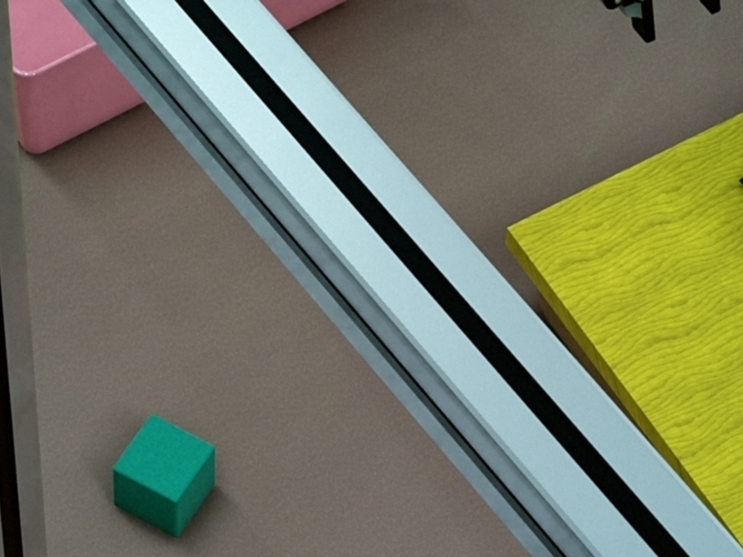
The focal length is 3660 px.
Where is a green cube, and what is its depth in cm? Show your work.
Position in the image: (184, 463)
Edge pixels: (140, 519), (186, 432)
Apparent size = √((186 − 140)² + (519 − 432)²) = 98 px
True size ≈ 6.8 cm
Depth = focal length × true size ÷ apparent size = 3660 × 6.8 ÷ 98 = 254.0 cm
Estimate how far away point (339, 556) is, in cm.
243.2
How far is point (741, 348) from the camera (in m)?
2.43
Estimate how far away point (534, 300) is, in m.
2.55
